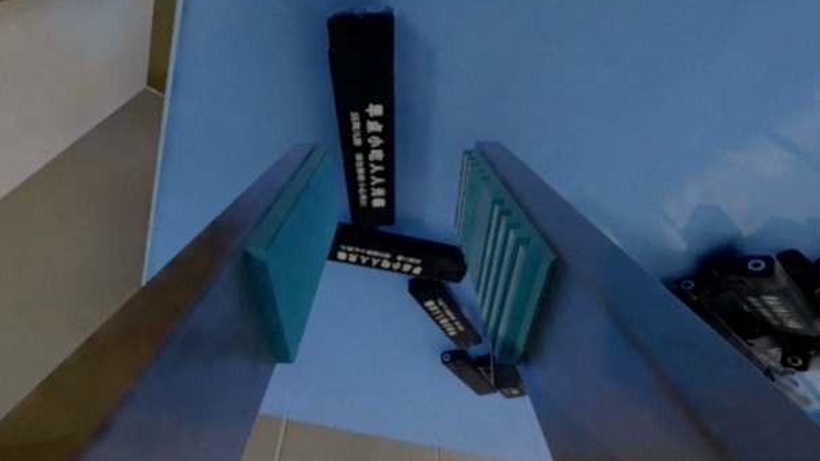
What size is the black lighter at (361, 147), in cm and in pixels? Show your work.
Actual span: about 7.7 cm
Edge pixels: (361, 7), (361, 226)
Span in pixels = 226 - 7 = 219 px
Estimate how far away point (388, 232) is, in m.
0.158
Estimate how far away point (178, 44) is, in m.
0.105
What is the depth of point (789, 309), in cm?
15.9
